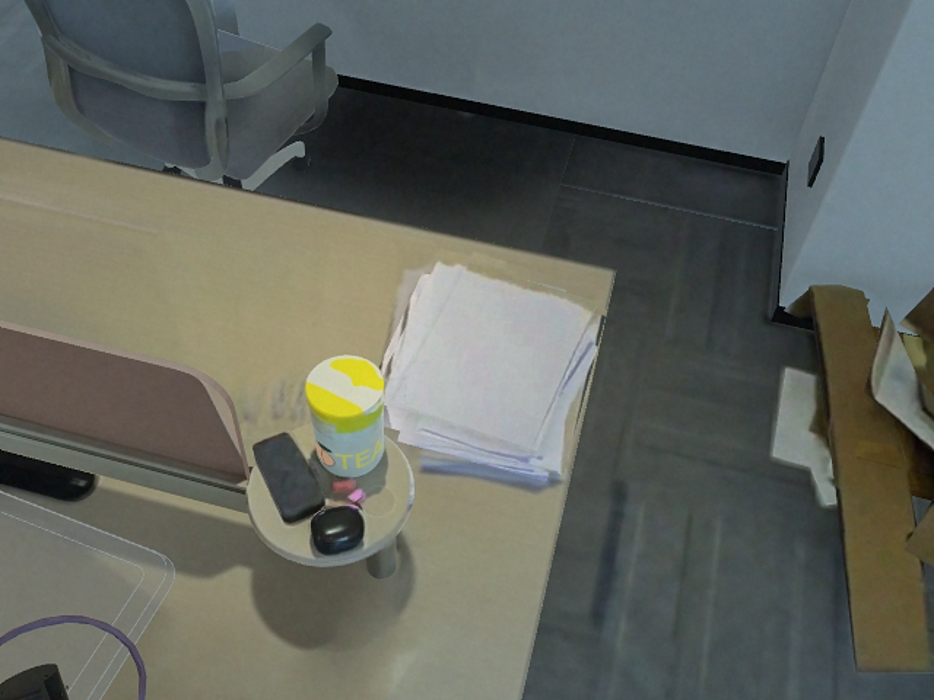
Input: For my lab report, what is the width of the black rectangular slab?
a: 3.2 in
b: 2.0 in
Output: b
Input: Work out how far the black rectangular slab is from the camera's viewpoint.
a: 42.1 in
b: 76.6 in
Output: a
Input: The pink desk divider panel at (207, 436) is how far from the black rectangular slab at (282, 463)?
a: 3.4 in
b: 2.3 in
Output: a
